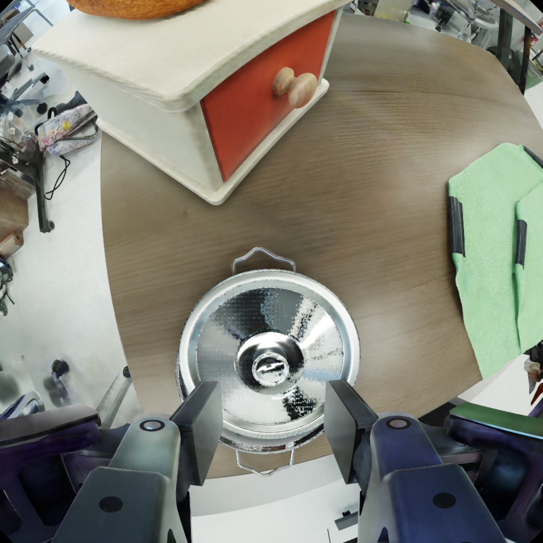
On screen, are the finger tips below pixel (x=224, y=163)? Yes.
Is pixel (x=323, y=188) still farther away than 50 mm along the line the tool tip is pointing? Yes.
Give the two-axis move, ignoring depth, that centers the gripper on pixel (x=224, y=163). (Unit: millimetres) In the plane at right angles to the fingers, the tool must move to align with pixel (x=224, y=163) by 28 mm to the left and 119 mm up.
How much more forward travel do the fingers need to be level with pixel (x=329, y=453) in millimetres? Counting only the direction the gripper points, pixel (x=329, y=453) is ahead of the jaw tips by 75 mm.
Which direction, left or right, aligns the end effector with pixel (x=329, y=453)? Pixel (x=329, y=453) is positioned to the gripper's right.
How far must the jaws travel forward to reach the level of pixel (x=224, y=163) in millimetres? Only counting the approach direction, pixel (x=224, y=163) is forward of the fingertip plane by 39 mm.
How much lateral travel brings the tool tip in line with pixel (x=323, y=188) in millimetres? For the fingers to line up with pixel (x=323, y=188), the hand should shift 36 mm to the right.
